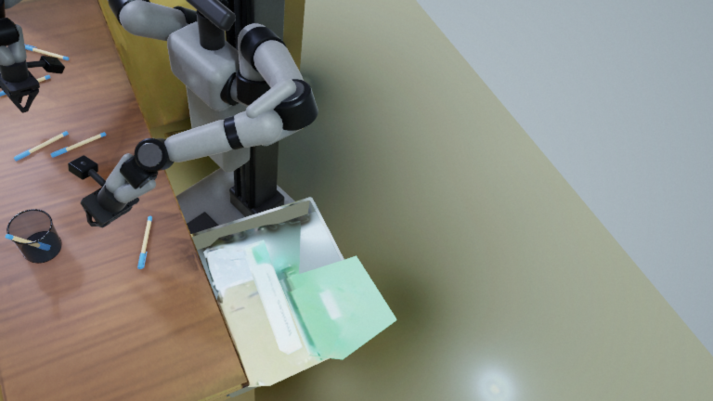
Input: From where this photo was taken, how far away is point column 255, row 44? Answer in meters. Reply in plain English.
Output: The distance from the camera to point column 255, row 44 is 1.26 metres.
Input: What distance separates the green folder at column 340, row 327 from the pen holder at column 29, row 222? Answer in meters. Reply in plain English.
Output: The direct distance between the green folder at column 340, row 327 and the pen holder at column 29, row 222 works out to 0.73 metres.
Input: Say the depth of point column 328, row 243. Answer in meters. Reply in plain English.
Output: The distance between the camera and point column 328, row 243 comes out to 1.49 metres.
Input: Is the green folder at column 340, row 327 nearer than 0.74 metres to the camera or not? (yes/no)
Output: no
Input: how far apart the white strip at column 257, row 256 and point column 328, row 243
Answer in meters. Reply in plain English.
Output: A straight line from the white strip at column 257, row 256 to point column 328, row 243 would be 0.18 metres long.
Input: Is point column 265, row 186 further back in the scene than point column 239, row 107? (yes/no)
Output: yes
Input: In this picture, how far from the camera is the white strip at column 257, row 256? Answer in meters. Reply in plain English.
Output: In camera coordinates, the white strip at column 257, row 256 has a depth of 1.41 metres.
